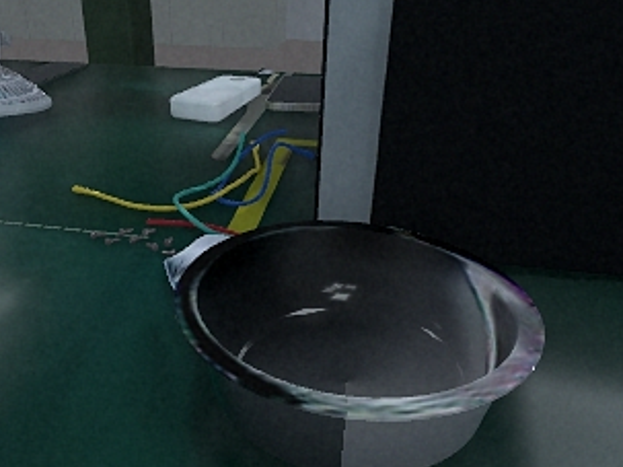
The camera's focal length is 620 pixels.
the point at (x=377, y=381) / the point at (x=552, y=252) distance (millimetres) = 186
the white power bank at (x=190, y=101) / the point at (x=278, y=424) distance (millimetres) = 574
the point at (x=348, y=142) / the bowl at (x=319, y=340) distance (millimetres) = 172
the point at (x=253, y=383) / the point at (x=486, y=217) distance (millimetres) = 259
